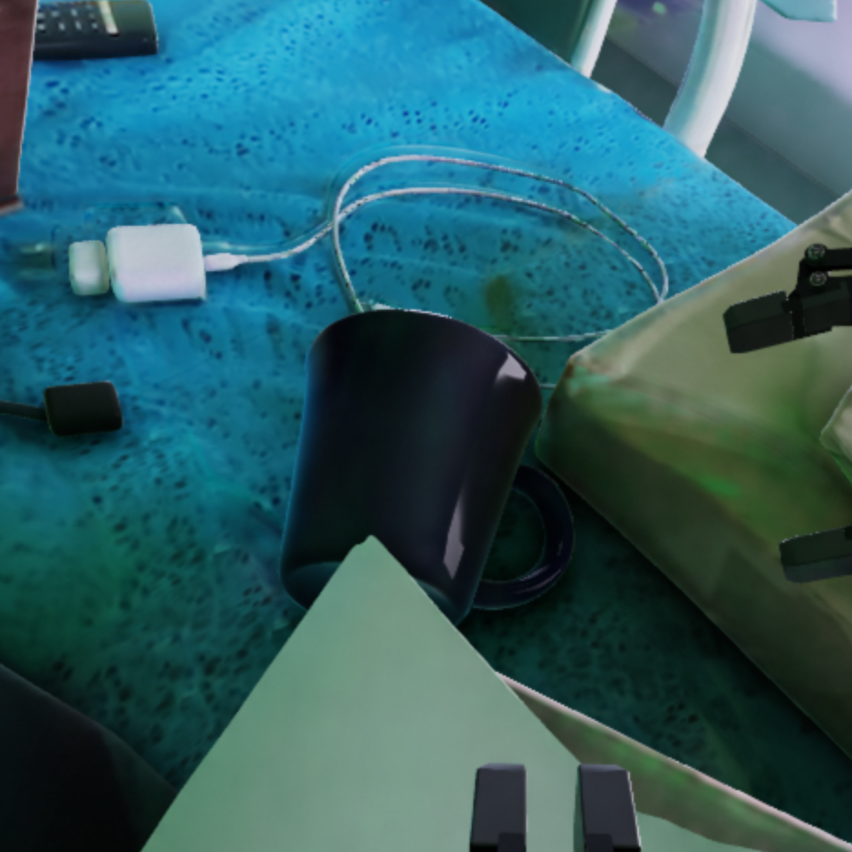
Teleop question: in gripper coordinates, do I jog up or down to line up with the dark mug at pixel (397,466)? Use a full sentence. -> For pointing at the dark mug at pixel (397,466), the required vertical shift in gripper coordinates is down.
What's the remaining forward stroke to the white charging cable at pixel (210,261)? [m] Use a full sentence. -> The approach-axis offset between the TCP and the white charging cable at pixel (210,261) is 0.364 metres.
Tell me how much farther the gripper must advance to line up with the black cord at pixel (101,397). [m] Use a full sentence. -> For the fingertips to be even with the black cord at pixel (101,397), the arm must advance 0.276 metres.
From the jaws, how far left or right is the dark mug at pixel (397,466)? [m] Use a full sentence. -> The lateral offset of the dark mug at pixel (397,466) from the gripper fingertips is 0.049 metres to the left.
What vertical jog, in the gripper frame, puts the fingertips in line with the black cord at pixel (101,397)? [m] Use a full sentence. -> The up/down offset of the black cord at pixel (101,397) from the tool axis, in the gripper frame, is 0.043 metres down.
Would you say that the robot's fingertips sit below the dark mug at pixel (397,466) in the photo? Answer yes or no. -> Yes.
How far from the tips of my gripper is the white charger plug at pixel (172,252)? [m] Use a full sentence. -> From the fingertips, the distance to the white charger plug at pixel (172,252) comes to 0.392 metres.
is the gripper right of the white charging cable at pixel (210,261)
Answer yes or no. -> Yes.
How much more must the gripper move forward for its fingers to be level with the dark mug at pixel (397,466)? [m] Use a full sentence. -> Along the tool axis, the dark mug at pixel (397,466) sits beyond the tool tip by 0.195 metres.
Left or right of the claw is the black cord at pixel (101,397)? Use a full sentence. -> To line up with the black cord at pixel (101,397), the gripper must shift left.
